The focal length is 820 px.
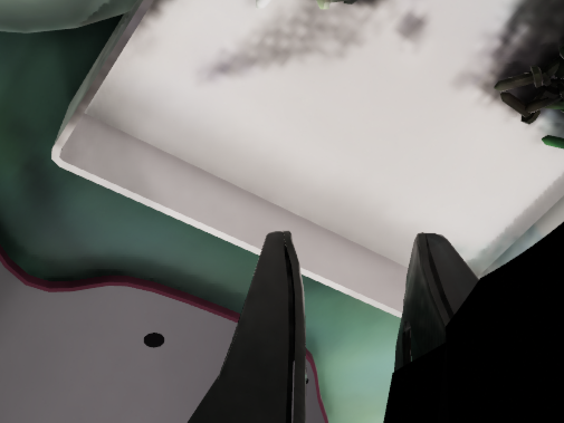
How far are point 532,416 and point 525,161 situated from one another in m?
0.179

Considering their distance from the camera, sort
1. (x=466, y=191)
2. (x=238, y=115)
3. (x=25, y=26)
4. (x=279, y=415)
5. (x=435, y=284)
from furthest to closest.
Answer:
1. (x=466, y=191)
2. (x=238, y=115)
3. (x=25, y=26)
4. (x=435, y=284)
5. (x=279, y=415)

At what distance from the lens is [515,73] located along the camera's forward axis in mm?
174

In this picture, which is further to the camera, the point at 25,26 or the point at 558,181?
the point at 558,181

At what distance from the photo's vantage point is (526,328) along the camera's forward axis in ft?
0.057

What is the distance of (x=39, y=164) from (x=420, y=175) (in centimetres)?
8.5

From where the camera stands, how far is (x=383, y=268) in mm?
199

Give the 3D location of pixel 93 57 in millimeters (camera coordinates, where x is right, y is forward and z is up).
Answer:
(-38, 162, 31)

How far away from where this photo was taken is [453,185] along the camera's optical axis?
0.191 m

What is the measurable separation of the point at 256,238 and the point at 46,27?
2.40 inches

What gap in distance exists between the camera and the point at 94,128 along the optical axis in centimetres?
16.6

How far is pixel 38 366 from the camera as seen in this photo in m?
0.207

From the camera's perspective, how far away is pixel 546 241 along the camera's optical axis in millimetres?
17

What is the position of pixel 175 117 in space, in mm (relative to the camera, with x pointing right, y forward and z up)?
(-22, 171, 20)

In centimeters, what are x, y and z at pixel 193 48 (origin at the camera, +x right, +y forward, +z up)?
(-1.7, 16.1, 3.2)

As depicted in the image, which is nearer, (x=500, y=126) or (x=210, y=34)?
(x=210, y=34)

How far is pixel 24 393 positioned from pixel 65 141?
0.295 feet

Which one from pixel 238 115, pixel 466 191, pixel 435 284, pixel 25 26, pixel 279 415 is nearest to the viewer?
pixel 279 415

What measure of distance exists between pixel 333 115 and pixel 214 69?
2.8 centimetres

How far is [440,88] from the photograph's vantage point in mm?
174

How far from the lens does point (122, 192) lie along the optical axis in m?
0.160

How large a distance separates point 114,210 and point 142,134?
0.023 m

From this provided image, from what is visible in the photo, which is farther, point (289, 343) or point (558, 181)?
point (558, 181)
